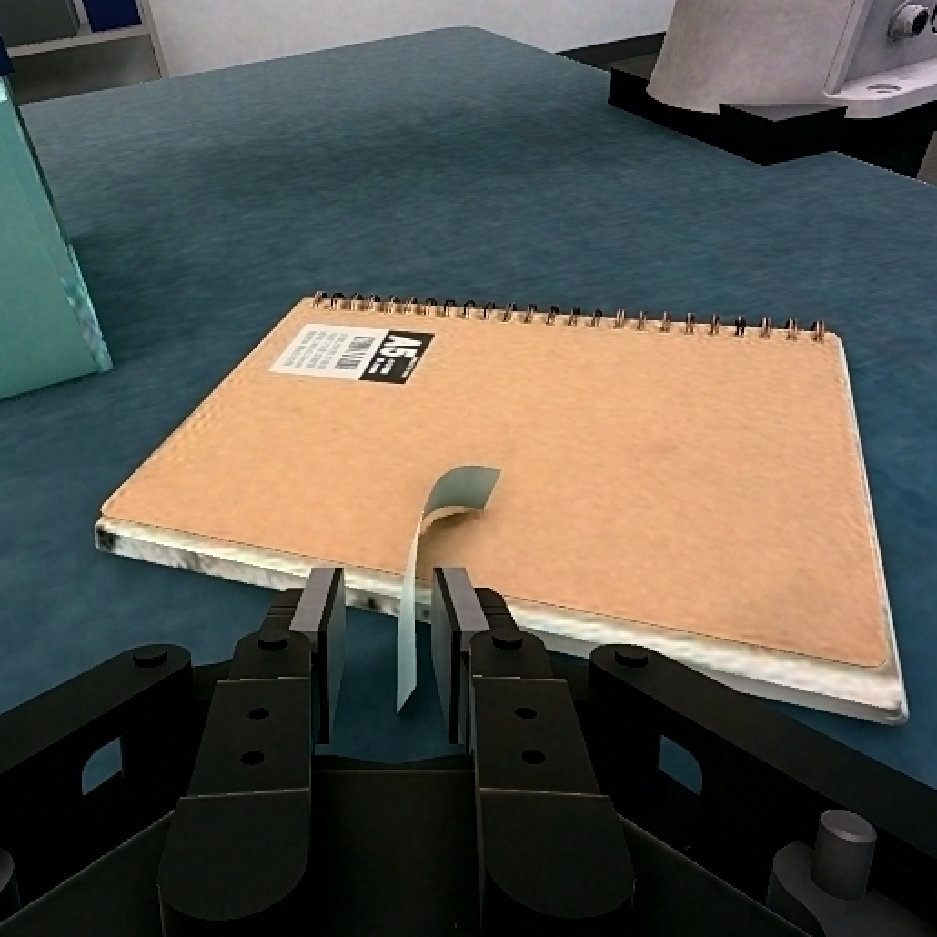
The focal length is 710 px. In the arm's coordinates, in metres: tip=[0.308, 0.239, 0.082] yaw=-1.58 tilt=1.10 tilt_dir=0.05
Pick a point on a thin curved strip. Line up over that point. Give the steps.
Thin curved strip: at (468, 481)
Going straight down, the gripper lands at: (398, 681)
Gap right in the image ~ 0.022 m
Gap up in the image ~ 0.049 m
Image right, in the arm's axes = (cos(yaw), sin(yaw)) = (cos(-1.58), sin(-1.58)) = (-0.009, -1.000)
Image up, in the arm's axes = (-sin(yaw), cos(yaw)) = (1.000, -0.009)
Move = gap right * image right + gap up * image up = 0.022 * (-0.009, -1.000) + 0.049 * (1.000, -0.009) = (0.049, -0.022) m
Target = tip + move = (0.308, 0.239) + (0.049, -0.022) = (0.357, 0.217) m
Distance to move = sqrt(0.049**2 + (-0.022)**2) = 0.054 m
Lined up before the move (within 0.02 m)? 0.054 >= 0.02, so no
